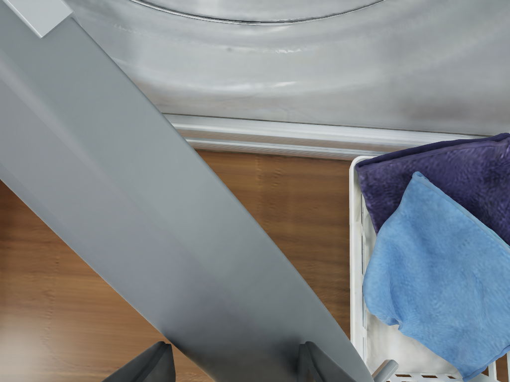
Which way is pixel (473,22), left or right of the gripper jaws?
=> right
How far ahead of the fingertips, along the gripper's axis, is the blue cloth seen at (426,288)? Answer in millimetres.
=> 171
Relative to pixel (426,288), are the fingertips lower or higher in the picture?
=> lower
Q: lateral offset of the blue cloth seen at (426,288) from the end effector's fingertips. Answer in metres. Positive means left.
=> -0.106
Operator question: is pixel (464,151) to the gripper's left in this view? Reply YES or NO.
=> NO
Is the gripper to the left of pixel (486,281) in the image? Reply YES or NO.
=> YES
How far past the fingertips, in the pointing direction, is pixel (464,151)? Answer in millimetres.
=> 206
